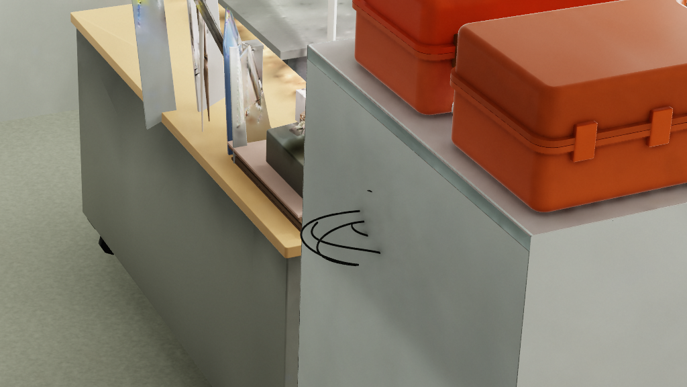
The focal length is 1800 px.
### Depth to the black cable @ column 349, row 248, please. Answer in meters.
Around 3.7 m.

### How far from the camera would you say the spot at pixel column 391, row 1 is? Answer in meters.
Around 3.6 m.

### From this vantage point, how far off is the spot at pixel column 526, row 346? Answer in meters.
Around 3.2 m.

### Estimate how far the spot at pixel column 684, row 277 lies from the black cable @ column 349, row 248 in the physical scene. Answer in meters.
Around 0.7 m.

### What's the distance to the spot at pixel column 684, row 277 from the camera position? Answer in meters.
Around 3.3 m.

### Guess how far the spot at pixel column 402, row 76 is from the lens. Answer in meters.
Around 3.6 m.

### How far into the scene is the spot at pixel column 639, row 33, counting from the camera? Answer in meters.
Around 3.3 m.

